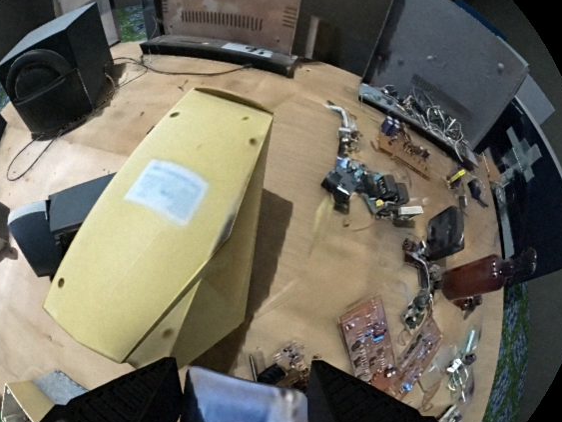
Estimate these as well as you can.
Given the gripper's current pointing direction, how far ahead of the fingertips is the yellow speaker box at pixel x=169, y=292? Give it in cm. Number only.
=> 6.3
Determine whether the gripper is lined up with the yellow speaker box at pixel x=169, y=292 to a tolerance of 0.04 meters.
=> No.
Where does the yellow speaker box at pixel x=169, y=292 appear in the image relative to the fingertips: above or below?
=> Above.
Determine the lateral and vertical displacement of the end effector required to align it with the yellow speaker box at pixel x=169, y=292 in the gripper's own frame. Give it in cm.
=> 5.3 to the left; 1.6 up
